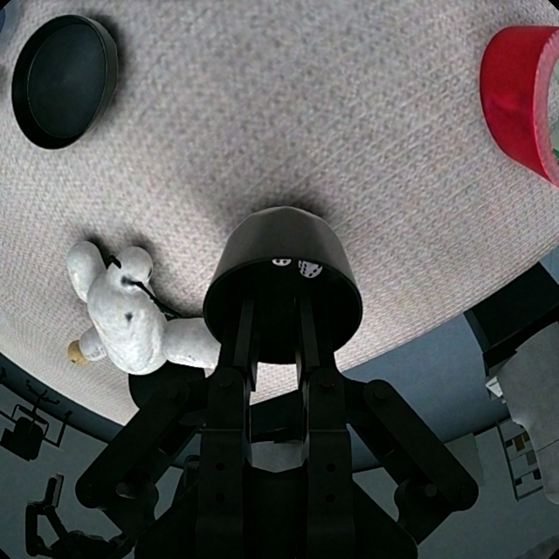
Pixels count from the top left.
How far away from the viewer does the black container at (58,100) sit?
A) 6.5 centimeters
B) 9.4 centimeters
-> B
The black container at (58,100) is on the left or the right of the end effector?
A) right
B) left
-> B
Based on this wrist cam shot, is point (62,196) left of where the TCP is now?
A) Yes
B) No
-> A
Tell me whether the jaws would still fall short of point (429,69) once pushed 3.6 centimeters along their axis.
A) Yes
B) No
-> A
